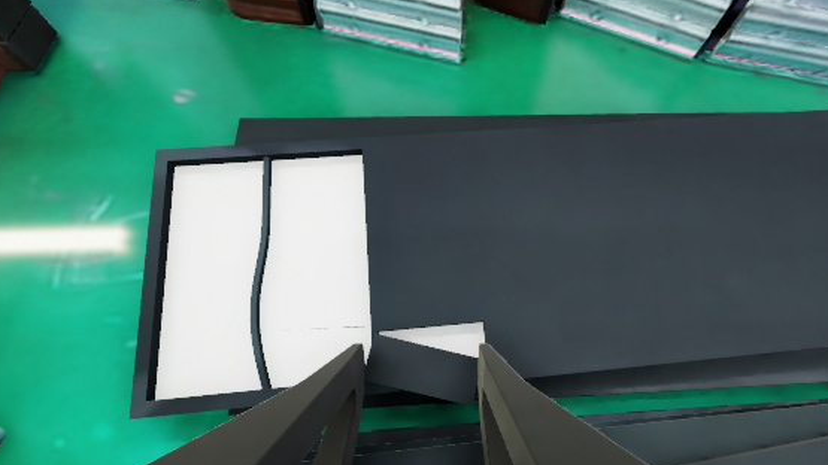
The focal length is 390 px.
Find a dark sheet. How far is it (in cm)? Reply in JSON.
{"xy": [772, 425], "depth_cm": 12.3}
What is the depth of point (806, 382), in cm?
14.3
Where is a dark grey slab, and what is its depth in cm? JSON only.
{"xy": [414, 365], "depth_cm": 12.8}
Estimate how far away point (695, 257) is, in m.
0.144
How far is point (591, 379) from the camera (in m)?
0.141
